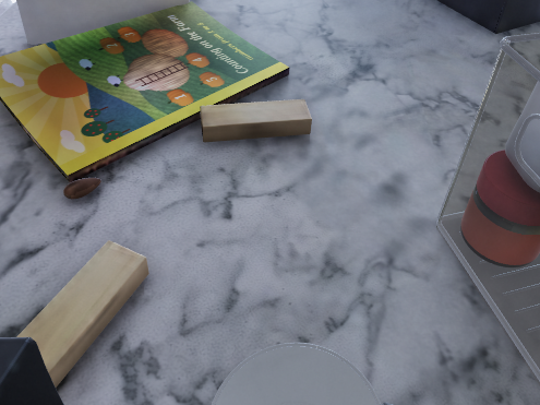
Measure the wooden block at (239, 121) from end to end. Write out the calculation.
True size ≈ 7.6 cm
Opposite edges: (200, 124), (310, 116)
Size in the image = √((310 - 200)² + (124 - 116)²) = 110 px
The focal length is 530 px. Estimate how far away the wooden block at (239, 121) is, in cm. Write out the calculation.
Depth = focal length × true size / size in the image = 530 × 7.6 / 110 = 36.6 cm
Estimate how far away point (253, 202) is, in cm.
32.3
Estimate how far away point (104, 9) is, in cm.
45.2
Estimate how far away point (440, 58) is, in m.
0.469
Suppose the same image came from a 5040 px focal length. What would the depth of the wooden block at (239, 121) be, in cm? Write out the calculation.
Depth = focal length × true size / size in the image = 5040 × 7.6 / 110 = 348.2 cm
